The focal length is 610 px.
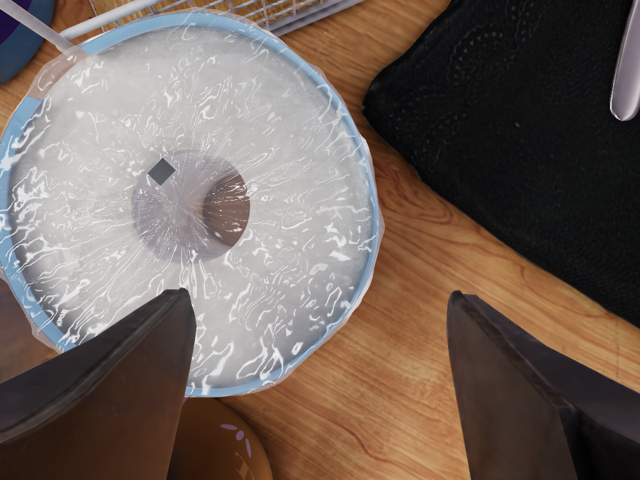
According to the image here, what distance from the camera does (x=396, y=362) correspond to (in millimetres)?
288

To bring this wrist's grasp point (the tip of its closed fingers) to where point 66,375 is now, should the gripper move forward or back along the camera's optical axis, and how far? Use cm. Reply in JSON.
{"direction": "back", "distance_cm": 5.0}

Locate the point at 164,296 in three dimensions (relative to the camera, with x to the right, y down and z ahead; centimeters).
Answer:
(-3.5, 1.3, 13.7)

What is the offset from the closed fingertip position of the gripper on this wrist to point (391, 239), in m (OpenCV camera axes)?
(0.033, -0.011, 0.145)

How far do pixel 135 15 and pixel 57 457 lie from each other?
0.775 feet

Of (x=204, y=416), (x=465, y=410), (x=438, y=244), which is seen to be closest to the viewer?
(x=465, y=410)

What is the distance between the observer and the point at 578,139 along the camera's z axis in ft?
0.92

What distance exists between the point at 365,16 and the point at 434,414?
0.19 m

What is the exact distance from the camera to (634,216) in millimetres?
281

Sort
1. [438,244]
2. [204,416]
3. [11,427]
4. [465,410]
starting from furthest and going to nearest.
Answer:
[438,244]
[204,416]
[465,410]
[11,427]

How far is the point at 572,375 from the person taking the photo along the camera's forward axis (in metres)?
0.09

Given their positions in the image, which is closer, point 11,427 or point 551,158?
point 11,427

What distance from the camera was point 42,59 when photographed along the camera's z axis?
0.29 metres

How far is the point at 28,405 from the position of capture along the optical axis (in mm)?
81

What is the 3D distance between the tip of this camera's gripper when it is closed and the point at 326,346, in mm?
152

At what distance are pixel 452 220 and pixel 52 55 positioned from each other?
0.20m

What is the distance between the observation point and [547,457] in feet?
0.28

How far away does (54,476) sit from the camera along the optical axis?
3.07 inches

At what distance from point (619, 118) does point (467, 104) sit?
0.07m

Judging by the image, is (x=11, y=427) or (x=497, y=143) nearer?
(x=11, y=427)

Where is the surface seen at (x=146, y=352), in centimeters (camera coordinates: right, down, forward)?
(-3.2, 2.1, 11.3)

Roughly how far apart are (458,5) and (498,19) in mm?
18

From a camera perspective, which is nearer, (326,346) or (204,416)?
(204,416)

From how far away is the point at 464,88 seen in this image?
10.59 inches

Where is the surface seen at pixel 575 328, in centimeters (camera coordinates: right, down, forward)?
(12.0, 4.1, 28.7)

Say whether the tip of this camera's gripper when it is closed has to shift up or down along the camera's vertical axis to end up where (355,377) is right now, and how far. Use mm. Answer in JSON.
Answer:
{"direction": "down", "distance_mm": 54}

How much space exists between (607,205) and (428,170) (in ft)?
0.28
